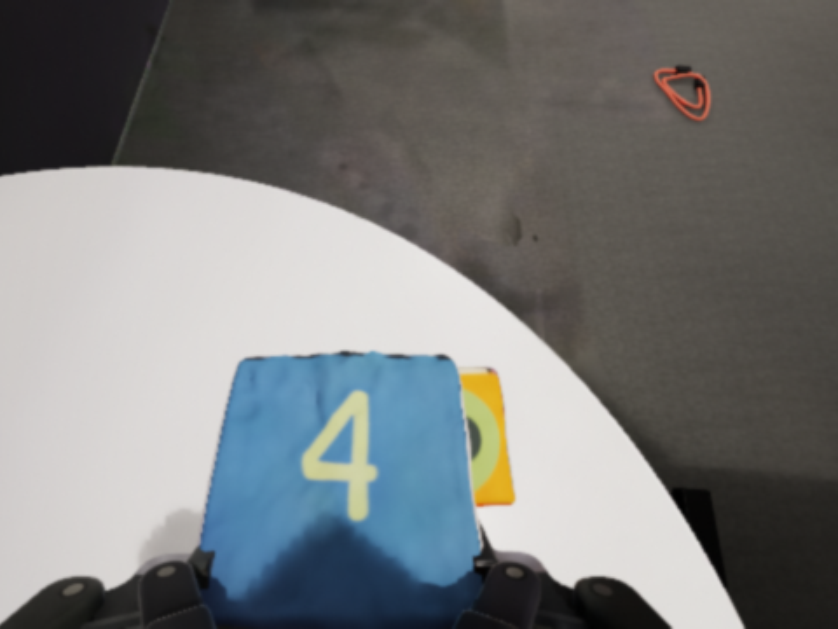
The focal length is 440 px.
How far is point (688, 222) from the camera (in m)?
1.275
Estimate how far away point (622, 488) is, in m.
0.315
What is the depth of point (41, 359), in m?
0.342
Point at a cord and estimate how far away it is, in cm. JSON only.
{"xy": [702, 84], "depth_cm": 145.6}
